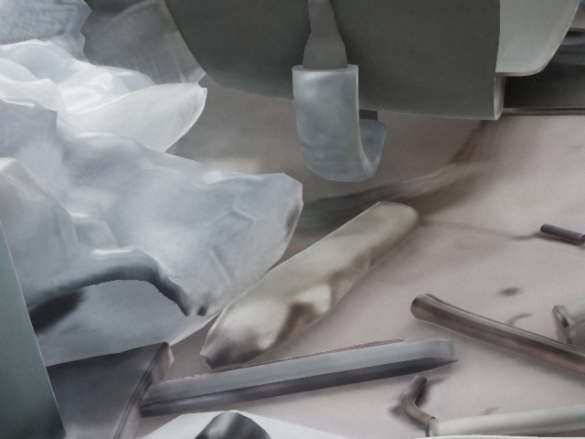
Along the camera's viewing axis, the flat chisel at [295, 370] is 62 centimeters out.
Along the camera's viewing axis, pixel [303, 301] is 65 centimeters out.
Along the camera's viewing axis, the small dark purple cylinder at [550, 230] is 70 centimeters out.
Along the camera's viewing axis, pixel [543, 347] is 61 centimeters out.
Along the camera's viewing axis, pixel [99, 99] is 79 centimeters out.
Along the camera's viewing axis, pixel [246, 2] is 68 centimeters out.
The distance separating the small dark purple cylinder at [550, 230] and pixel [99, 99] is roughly 21 centimeters.
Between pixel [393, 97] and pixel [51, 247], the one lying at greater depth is pixel [393, 97].
